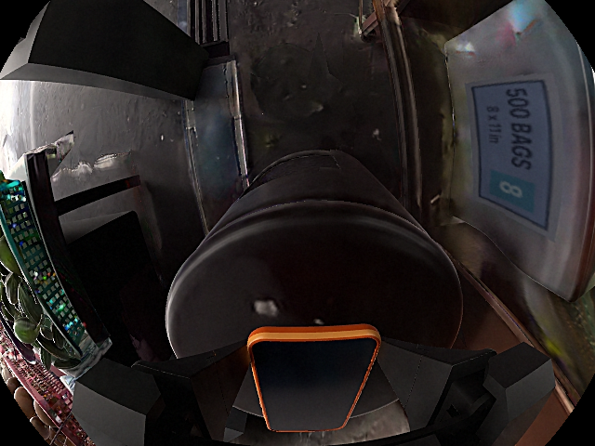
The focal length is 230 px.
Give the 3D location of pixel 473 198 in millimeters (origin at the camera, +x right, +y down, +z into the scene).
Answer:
(307, -43, 317)

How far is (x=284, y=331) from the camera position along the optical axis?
0.384 feet

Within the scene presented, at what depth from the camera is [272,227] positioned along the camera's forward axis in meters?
0.134

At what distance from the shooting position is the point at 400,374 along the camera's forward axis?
93mm

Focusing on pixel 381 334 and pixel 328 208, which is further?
pixel 381 334

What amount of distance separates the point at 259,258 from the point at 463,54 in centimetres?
43.5

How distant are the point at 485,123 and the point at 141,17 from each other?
56.2 centimetres

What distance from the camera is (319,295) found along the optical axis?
146 millimetres

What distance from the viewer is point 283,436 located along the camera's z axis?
12.54 inches

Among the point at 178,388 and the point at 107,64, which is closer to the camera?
the point at 178,388

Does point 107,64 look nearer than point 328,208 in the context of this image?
No

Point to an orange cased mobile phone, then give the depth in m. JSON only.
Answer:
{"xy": [294, 369], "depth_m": 0.124}

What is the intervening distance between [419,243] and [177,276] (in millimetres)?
174

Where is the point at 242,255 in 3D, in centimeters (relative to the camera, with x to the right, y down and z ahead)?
(-3.4, 2.0, 13.8)

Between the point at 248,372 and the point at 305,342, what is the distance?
4.32 inches

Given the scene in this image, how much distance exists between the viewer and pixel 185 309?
155mm

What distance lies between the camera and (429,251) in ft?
0.449

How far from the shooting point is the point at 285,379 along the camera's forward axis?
128 mm
